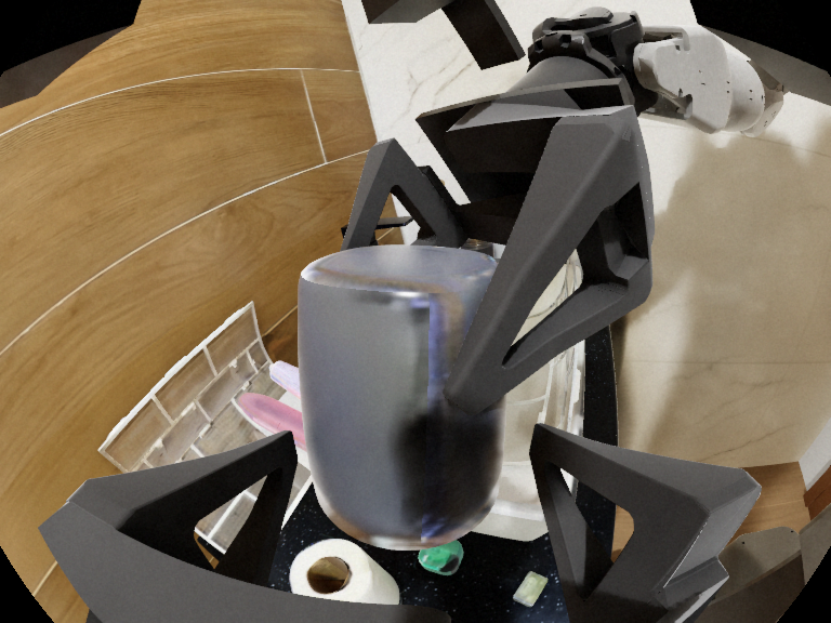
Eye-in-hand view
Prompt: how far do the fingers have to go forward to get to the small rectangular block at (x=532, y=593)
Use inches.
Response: ~2.0 inches

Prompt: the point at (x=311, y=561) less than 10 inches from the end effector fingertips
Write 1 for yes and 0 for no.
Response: 1

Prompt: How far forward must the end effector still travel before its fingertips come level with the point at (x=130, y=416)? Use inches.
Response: ~4.4 inches

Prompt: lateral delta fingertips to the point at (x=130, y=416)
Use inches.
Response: 11.7 inches left

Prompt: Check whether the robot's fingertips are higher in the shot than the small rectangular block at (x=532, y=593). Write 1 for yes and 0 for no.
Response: 1

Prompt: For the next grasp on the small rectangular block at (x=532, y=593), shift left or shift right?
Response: right

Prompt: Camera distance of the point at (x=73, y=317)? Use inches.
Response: ~8.1 inches

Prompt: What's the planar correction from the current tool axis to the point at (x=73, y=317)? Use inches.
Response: 13.9 inches left, 0.6 inches up

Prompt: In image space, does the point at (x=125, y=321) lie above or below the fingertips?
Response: above

